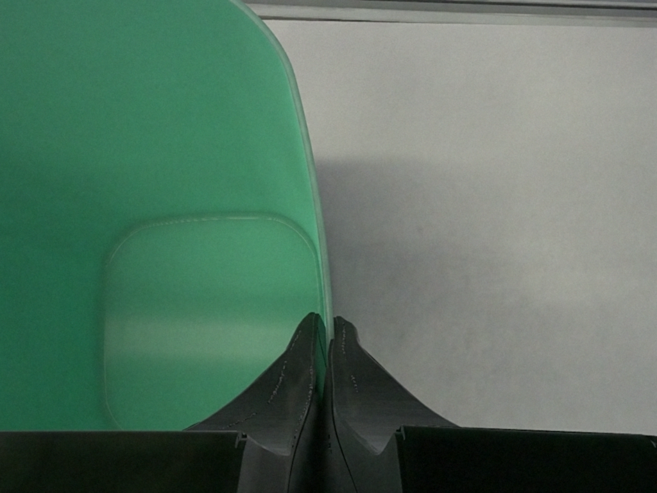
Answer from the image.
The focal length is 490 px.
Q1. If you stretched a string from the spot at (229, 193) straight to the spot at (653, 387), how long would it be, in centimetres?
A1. 34.8 centimeters

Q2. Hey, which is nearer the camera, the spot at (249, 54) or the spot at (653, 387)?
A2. the spot at (249, 54)

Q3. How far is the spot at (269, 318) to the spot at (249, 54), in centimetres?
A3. 25.3 centimeters

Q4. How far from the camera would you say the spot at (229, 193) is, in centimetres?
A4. 33.7 centimeters

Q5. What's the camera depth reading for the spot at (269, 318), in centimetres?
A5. 37.5 centimeters

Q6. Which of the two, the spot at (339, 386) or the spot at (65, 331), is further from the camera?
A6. the spot at (65, 331)

